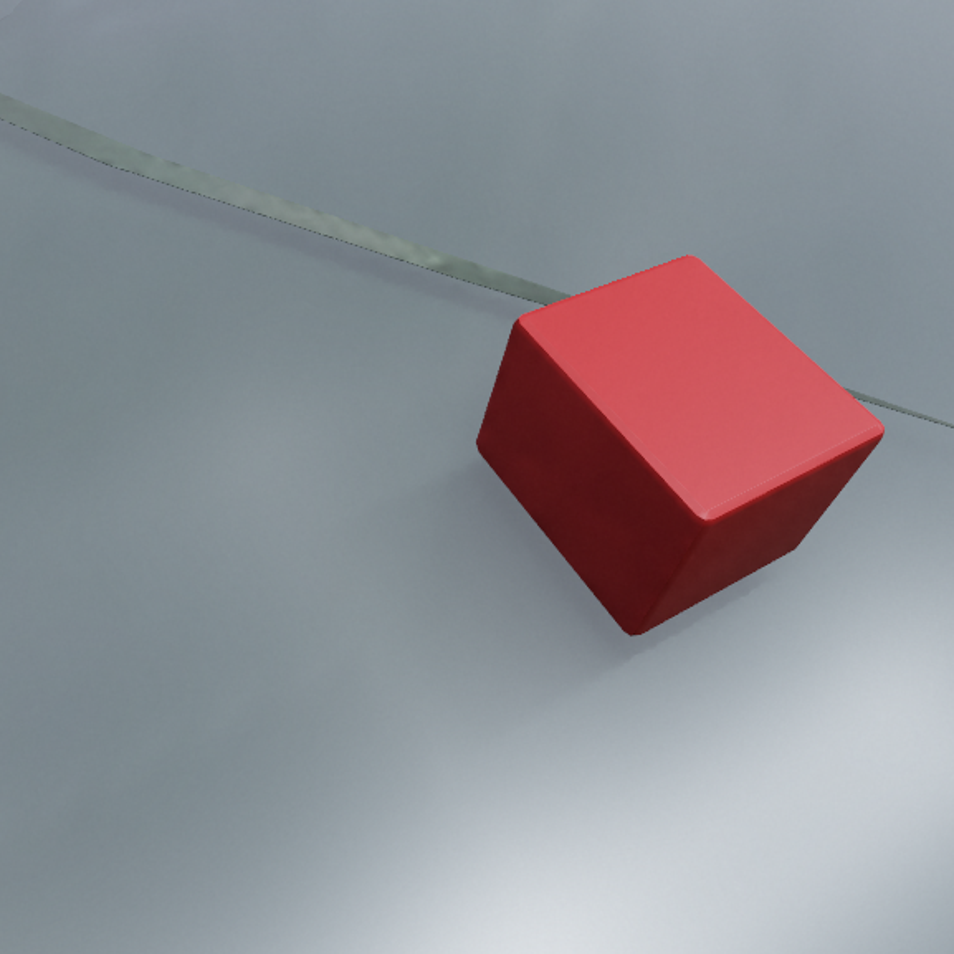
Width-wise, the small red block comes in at 3.0 centimetres.
